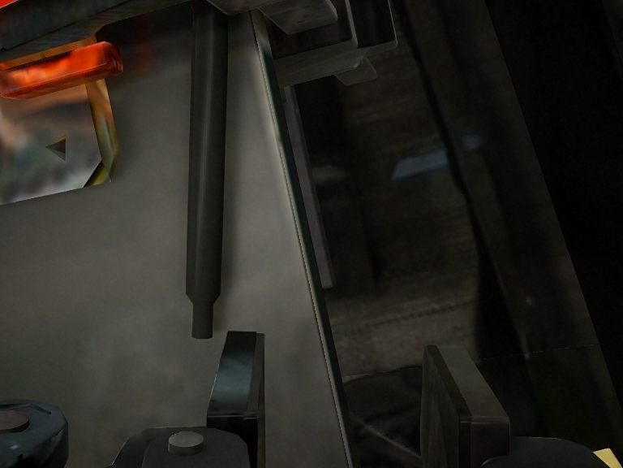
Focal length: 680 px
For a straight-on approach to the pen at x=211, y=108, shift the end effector 0.03m to the left and 0.05m up.
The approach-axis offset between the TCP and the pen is 0.07m.
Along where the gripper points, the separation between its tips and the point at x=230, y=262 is 0.08m.
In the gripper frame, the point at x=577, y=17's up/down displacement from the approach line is 0.07m up.
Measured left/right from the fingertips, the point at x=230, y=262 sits 0.03m to the left.
